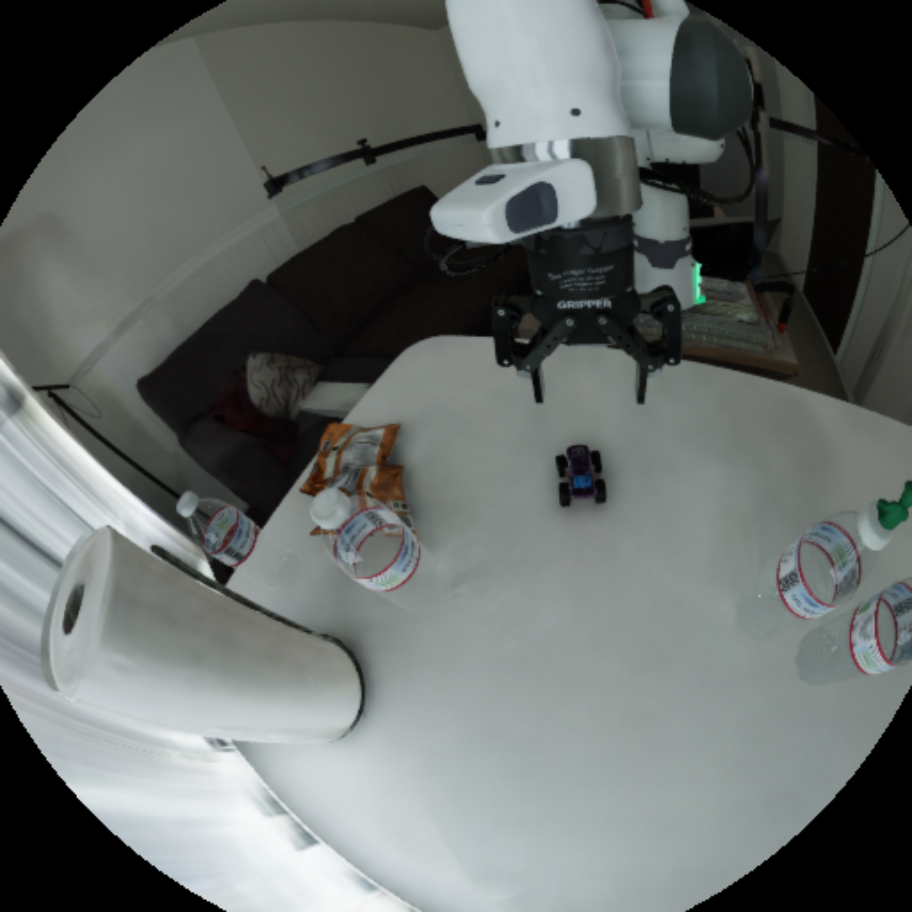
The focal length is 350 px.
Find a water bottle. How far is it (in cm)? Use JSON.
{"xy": [380, 545], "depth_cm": 24.1}
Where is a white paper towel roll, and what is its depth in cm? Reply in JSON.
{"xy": [114, 640], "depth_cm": 10.1}
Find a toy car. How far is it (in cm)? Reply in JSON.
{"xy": [579, 467], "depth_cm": 35.6}
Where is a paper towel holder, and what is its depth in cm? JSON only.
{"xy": [200, 576], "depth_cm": 22.4}
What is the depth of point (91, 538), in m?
0.144
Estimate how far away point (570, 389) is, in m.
0.498
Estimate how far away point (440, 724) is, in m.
0.272
